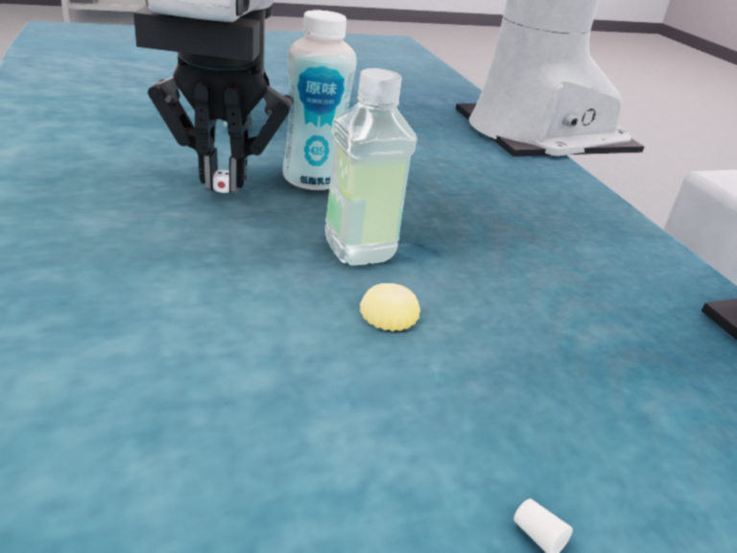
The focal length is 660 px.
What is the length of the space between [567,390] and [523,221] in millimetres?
256

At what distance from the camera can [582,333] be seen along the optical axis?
524mm

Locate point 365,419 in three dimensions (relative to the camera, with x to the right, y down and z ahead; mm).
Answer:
(-2, 91, 418)

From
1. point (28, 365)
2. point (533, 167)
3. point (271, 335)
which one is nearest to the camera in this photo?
point (28, 365)

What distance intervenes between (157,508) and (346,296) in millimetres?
232

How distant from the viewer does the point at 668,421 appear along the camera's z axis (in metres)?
0.45

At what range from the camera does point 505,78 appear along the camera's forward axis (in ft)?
2.73

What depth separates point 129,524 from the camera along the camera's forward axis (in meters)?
0.34

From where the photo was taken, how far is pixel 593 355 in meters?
0.50

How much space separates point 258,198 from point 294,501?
0.36 meters

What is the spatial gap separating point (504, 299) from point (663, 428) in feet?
0.53

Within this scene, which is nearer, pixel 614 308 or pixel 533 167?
pixel 614 308

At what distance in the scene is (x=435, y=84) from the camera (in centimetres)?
105.6

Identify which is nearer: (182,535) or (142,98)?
(182,535)

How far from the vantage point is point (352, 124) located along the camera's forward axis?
509mm

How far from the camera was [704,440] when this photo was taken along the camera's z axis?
437 mm

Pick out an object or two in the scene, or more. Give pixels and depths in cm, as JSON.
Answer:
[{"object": "yellow fluted dome", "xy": [387, 313], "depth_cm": 49.0}, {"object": "clear bottle", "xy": [362, 219], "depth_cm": 54.1}]

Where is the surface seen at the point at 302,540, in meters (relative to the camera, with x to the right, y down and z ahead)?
(-0.034, 0.137, 0.340)
